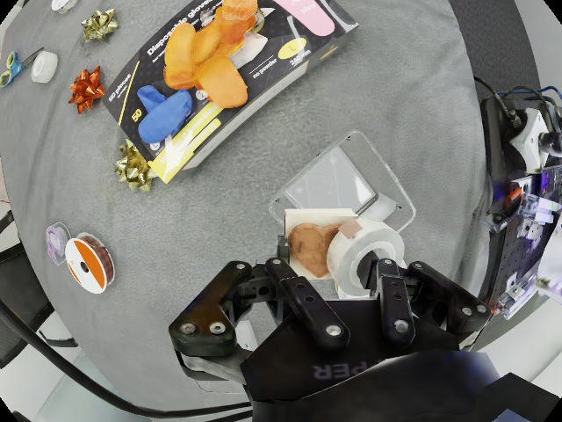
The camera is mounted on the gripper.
> Which side would I find the tartan ribbon spool near (94, 253) on relative to my fingers, left or right? Reply in plain English.
With respect to the fingers, the tartan ribbon spool near (94, 253) is located on the left.
> How far must the end effector move forward until its tips are level with the tartan ribbon spool near (94, 253)? Reply in plain English.
Ignoring sideways offset, the tartan ribbon spool near (94, 253) is ahead of the fingertips along the gripper's axis by 3.2 in.
> distance from camera to the gold bow near (109, 25)? Reply in plain English.
The depth of the gold bow near (109, 25) is 7.2 in.
> Measure the sideways offset of the gold bow near (109, 25) from the jaws. Reply in plain English.
The left/right displacement of the gold bow near (109, 25) relative to the tool tip is 10.3 in to the left.
> Find: distance between gripper tips and the emergency stop box near (528, 149). Reply in plain English.
Straight-line range from the fingertips to the emergency stop box near (528, 149): 13.8 in.
